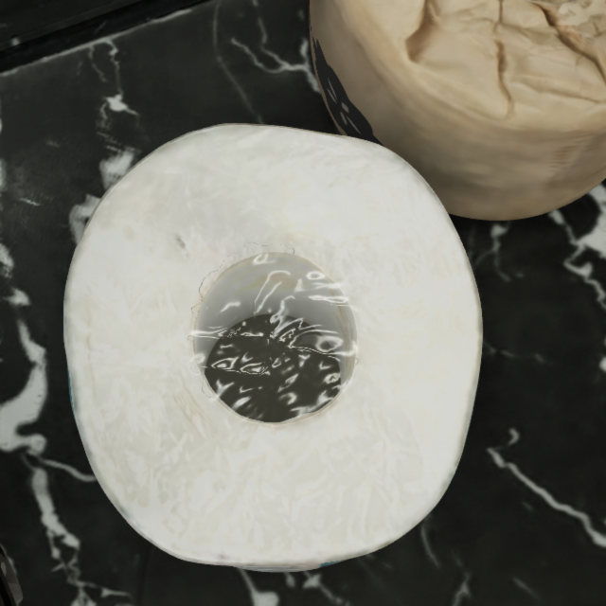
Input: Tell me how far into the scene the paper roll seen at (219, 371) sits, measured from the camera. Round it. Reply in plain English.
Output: It's about 49 centimetres away.
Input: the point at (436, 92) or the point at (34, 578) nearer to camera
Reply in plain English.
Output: The point at (436, 92).
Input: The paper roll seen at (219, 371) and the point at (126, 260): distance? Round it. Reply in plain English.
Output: They're about 4 centimetres apart.
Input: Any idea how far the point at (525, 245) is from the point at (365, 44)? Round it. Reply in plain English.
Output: It comes to 13 centimetres.
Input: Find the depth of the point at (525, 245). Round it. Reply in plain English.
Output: The depth is 60 centimetres.
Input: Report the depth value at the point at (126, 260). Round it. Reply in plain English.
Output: Estimated at 49 centimetres.
